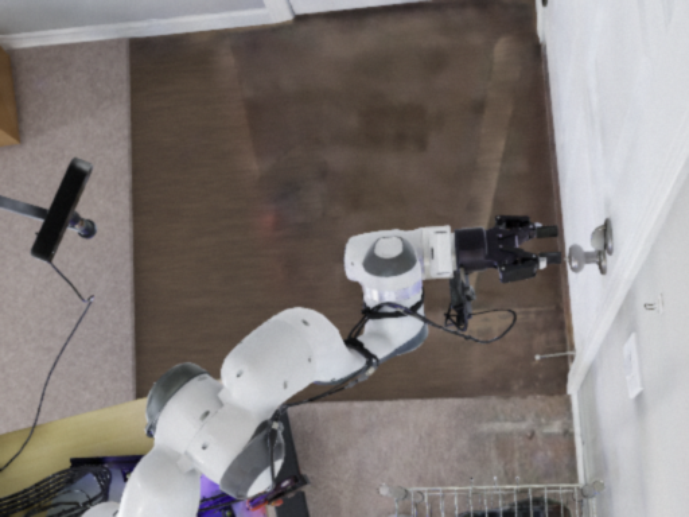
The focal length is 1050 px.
How much distance lies between the wire rack at (591, 489) and the light switch at (629, 346), point to point? In meters, please. A rough figure will do.
Answer: 0.5 m.
I'd like the distance from the camera to the wire rack at (591, 489). In meters, please. A rough figure will do.
Answer: 1.9 m.
So how far is point (364, 264) from point (651, 370)? In meters, please. A rough figure will do.
Answer: 0.5 m.
How far does the light switch at (629, 346) lie from the point of view of this shot? In meters, please. A rough figure will do.
Answer: 1.5 m.
Need the closer of point (257, 295) and point (221, 414) to the camera.
Answer: Point (221, 414).
Pick the nearer of point (194, 4) and point (645, 427).
Answer: Point (645, 427).
What's the z-distance of point (362, 346) from the camera? In meters, please. A rough figure will do.
Answer: 1.6 m.
Please tell me the depth of point (364, 264) as seen from the camera. In meters, please. A rough figure will do.
Answer: 1.7 m.
